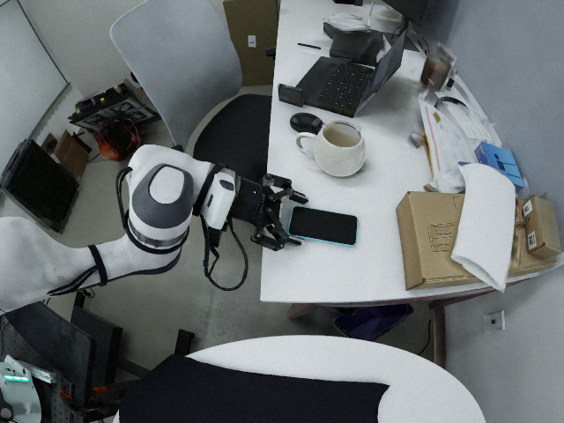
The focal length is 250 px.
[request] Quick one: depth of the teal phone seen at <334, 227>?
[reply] The distance between the lens and the teal phone seen at <334, 227> is 49.3 centimeters.
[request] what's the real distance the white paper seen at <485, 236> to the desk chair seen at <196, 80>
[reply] Straight-line distance, the white paper seen at <485, 236> to the desk chair seen at <196, 80>: 99.5 centimeters.
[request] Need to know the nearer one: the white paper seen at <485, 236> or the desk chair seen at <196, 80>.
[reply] Comparing the white paper seen at <485, 236> and the desk chair seen at <196, 80>, the smaller distance from the camera belongs to the white paper.
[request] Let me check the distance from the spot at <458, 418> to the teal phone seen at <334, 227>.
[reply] A straight line from the spot at <458, 418> to the teal phone seen at <334, 227> would be 51.5 centimeters long.
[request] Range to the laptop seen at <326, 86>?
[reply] Relative to the camera, the laptop seen at <326, 86> sits at a depth of 70.0 centimeters.
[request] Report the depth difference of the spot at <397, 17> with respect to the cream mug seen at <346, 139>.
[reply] From the camera, the spot at <397, 17> is more distant than the cream mug seen at <346, 139> by 51.5 centimeters.
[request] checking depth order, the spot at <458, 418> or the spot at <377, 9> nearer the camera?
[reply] For the spot at <458, 418> versus the spot at <377, 9>, closer to the camera is the spot at <458, 418>.
